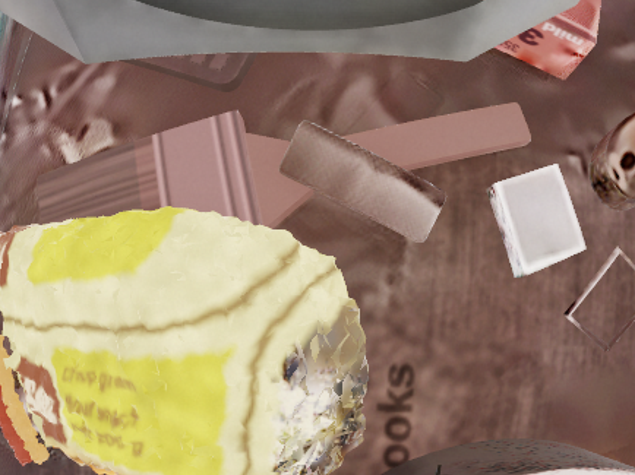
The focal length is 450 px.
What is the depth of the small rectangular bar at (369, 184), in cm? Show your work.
True size ≈ 7.0 cm
Opposite edges: (289, 144), (435, 218)
Apparent size = sqrt((435 - 289)^2 + (218 - 144)^2) = 164 px
Depth = focal length * true size / apparent size = 450 * 7.0 / 164 = 19.2 cm
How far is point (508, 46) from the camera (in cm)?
20.2
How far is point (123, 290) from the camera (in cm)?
14.8
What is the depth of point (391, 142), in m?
0.196
